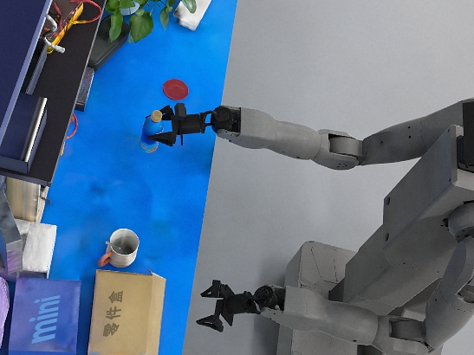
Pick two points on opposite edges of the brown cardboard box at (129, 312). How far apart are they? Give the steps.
Actual size ≈ 19.2 cm
Edges: (91, 309), (161, 316)
Size in pixels = √((161 − 91)² + (316 − 309)²) = 70 px
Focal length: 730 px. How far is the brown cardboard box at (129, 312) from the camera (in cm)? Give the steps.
Depth = focal length × actual size / size in pixels = 730 × 19.2 / 70 = 200.2 cm
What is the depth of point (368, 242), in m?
2.404
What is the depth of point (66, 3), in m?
1.853
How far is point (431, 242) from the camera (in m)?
2.003
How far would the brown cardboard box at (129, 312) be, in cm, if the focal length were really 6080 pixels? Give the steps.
Depth = focal length × actual size / size in pixels = 6080 × 19.2 / 70 = 1667.7 cm
